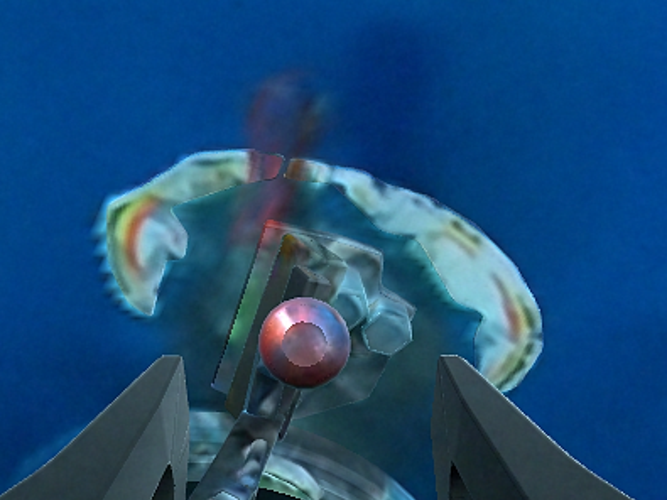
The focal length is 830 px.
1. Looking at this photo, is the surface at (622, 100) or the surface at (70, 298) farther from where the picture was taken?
The surface at (70, 298).
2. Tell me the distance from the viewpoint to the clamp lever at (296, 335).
121 millimetres.
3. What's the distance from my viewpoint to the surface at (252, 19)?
182 millimetres.
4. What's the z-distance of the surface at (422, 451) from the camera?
235 millimetres.
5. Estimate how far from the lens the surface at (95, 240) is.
213 millimetres.
